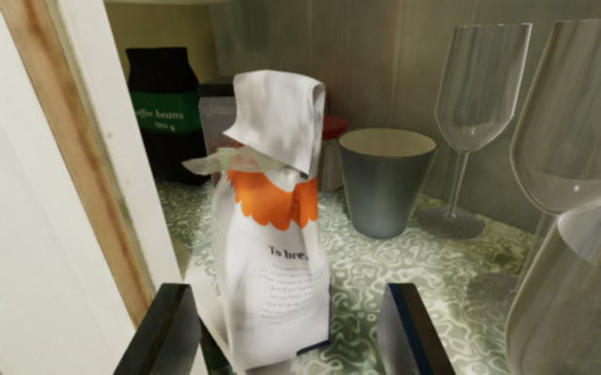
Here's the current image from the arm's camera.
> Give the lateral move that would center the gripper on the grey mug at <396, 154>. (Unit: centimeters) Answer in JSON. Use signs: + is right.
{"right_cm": 11}
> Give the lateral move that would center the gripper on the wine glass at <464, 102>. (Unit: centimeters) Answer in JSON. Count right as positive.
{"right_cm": 14}
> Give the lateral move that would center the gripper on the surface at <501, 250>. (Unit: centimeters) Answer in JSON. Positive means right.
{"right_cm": 20}
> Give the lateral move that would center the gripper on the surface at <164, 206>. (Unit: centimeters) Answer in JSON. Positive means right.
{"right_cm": -18}
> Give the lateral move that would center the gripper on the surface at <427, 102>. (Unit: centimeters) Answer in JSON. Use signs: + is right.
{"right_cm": 16}
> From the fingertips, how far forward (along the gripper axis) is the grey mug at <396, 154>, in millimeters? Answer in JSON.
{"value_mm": 261}
